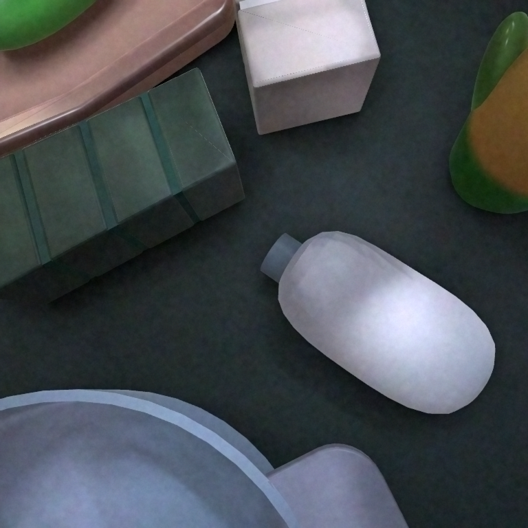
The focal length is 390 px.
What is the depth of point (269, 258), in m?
0.13
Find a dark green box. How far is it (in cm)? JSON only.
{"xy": [135, 201], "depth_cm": 12.0}
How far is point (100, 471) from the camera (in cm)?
13.2
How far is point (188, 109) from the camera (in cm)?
12.5
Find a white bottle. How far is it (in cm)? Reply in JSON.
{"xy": [348, 314], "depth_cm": 10.7}
